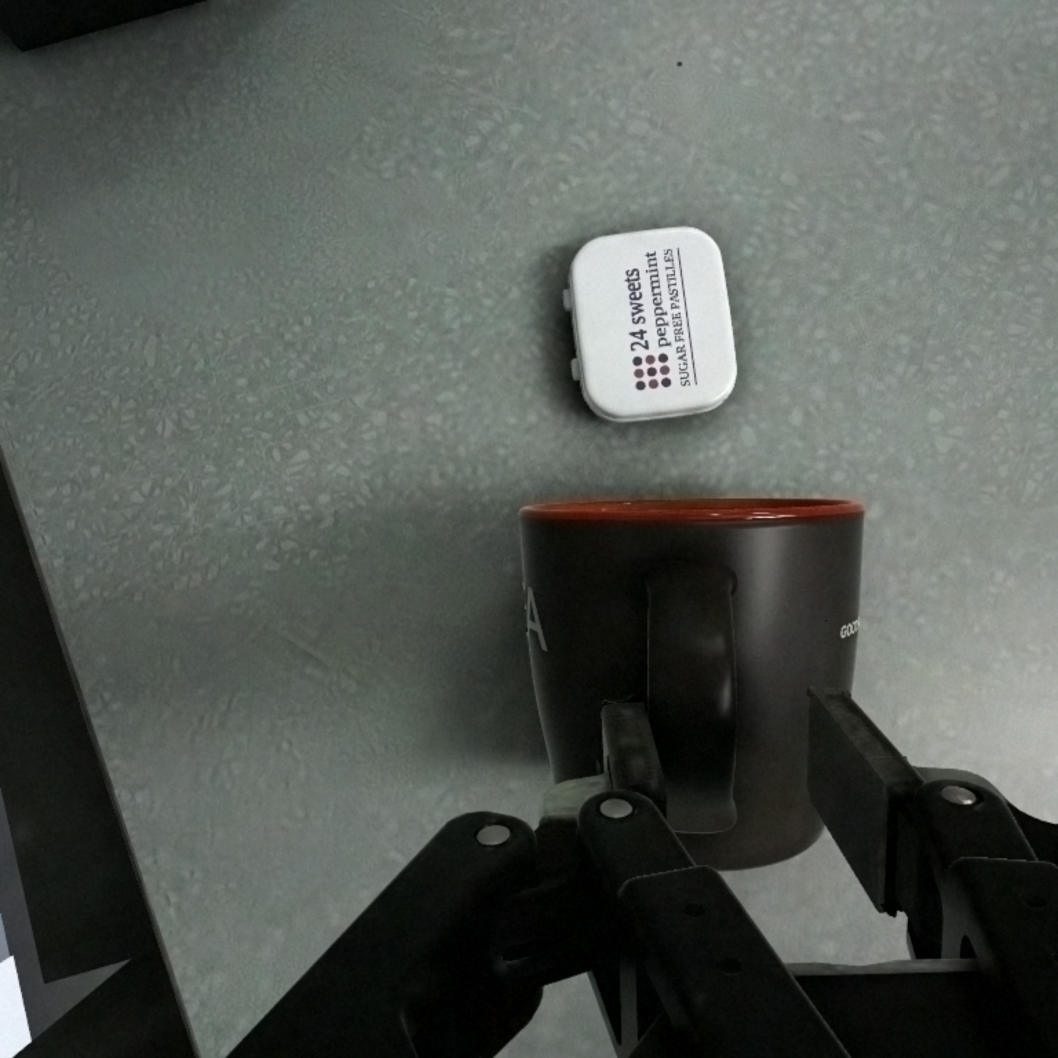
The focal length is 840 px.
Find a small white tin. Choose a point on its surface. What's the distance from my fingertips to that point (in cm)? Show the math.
Where the fingertips would meet: at (725, 745), depth ≈ 16.7 cm
Small white tin: at (631, 316), depth ≈ 26.2 cm
Forward = object depth - fingertip depth = 26.2 - 16.7 = 9.5 cm
Right of the fingertips ≈ -0.7 cm
Down from the fingertips ≈ -11.0 cm
Straight-line distance = √(forward² + right² + down²) = √(9.5² + (-0.7)² + (-11.0)²) = 14.6 cm
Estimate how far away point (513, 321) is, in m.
0.279
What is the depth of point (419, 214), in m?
0.284
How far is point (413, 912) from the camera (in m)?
0.099
